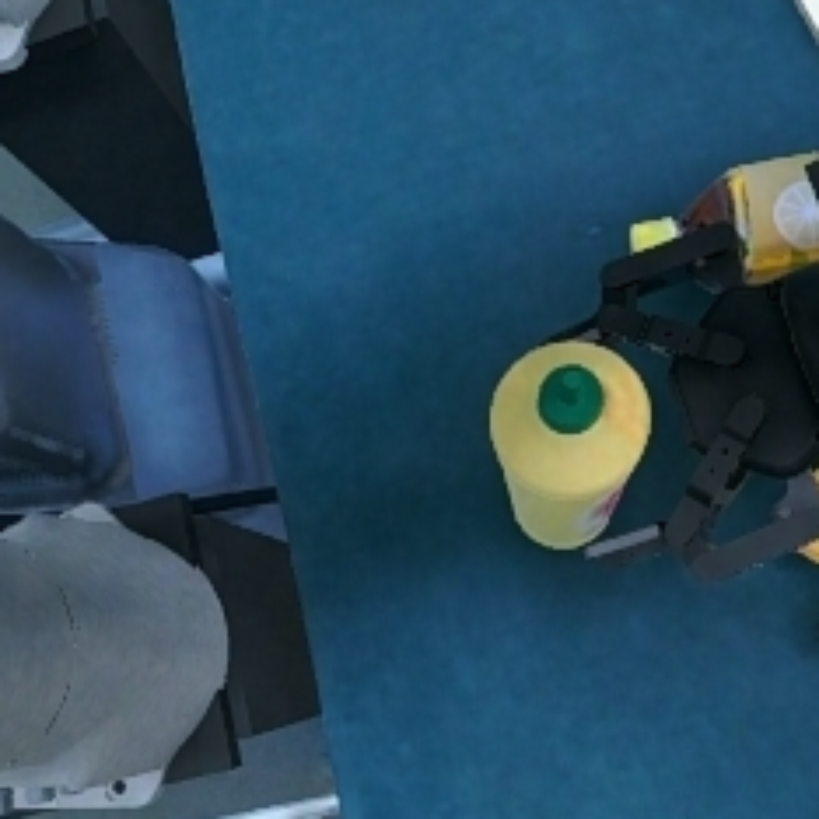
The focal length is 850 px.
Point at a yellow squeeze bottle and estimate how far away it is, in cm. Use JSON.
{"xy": [568, 481], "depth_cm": 30.4}
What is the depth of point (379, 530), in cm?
51.2
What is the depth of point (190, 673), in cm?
47.9
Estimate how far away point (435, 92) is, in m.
0.54
